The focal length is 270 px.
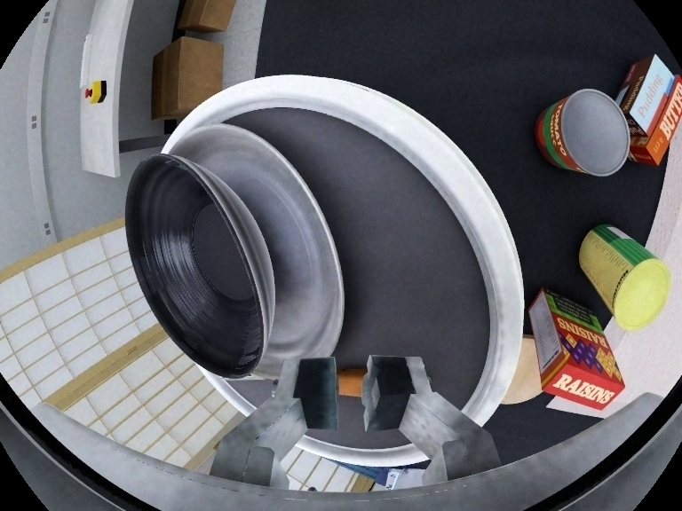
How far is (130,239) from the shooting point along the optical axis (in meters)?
0.155

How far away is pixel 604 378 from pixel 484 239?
0.639ft

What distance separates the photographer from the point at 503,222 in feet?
0.326

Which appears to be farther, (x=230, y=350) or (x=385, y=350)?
(x=230, y=350)

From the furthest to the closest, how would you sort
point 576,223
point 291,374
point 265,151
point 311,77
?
point 576,223 > point 265,151 > point 311,77 > point 291,374

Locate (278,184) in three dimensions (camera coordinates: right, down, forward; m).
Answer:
(-0.032, -0.037, 0.132)

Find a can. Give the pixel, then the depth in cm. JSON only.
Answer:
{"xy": [595, 127], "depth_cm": 11.1}

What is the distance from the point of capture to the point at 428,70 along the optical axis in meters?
0.213

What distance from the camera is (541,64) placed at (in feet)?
0.519

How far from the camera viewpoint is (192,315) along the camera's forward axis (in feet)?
0.596

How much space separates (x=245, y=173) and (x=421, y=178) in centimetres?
9.5

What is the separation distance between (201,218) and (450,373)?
18.4 cm

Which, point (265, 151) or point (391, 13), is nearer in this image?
point (265, 151)

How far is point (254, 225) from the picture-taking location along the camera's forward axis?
117 mm

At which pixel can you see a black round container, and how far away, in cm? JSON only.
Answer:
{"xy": [186, 247], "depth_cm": 18.1}

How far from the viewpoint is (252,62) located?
108.7 cm

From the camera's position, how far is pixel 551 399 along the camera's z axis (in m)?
0.267

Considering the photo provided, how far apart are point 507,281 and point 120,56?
1188mm

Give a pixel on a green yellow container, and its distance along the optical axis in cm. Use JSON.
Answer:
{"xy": [605, 264], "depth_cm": 14.8}

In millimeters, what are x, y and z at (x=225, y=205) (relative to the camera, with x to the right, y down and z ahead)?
(-46, -20, 98)
